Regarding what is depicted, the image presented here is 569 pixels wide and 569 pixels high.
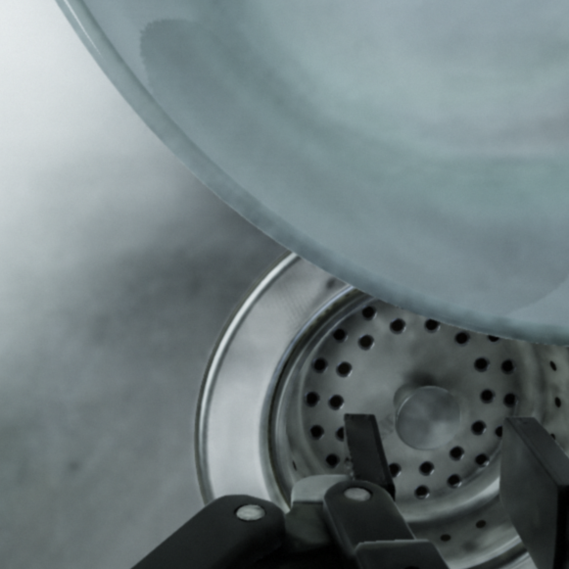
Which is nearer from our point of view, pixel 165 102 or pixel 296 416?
pixel 165 102

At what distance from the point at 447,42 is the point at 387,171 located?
1.25 inches

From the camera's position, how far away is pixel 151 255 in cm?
16.1

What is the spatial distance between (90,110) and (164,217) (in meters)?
0.027

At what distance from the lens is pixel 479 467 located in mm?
208

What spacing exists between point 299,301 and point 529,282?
2.58 inches

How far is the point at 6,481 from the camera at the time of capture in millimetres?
167

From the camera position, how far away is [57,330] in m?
0.162

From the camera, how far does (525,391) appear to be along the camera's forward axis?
202 millimetres

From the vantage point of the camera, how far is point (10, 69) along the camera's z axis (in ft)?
0.491

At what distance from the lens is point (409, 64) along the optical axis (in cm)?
15.3

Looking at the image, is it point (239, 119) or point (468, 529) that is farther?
point (468, 529)

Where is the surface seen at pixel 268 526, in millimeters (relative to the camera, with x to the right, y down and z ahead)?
(-2, 38, 111)

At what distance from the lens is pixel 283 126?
138 mm

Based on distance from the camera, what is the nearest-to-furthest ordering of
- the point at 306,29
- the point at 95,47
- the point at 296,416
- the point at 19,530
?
the point at 95,47 → the point at 306,29 → the point at 19,530 → the point at 296,416

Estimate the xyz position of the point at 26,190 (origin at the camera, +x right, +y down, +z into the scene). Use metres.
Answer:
(-0.056, -0.020, 0.155)

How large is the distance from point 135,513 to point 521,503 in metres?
0.089

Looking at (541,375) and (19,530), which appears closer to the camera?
(19,530)

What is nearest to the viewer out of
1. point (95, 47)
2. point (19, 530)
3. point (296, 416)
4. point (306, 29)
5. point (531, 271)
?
point (95, 47)

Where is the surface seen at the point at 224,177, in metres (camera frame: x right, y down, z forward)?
(-0.008, -0.013, 0.090)

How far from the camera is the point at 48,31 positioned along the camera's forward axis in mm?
149

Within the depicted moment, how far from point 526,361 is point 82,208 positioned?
12.4 centimetres
